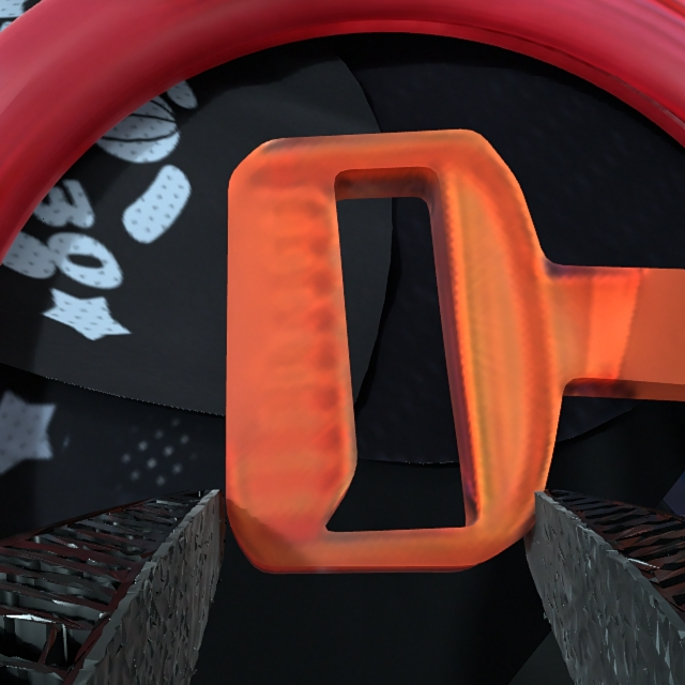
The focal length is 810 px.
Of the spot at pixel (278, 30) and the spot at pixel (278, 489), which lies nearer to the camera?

the spot at pixel (278, 489)

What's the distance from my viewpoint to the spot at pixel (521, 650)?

about 8.4 inches

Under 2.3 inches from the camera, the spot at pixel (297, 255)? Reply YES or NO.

NO

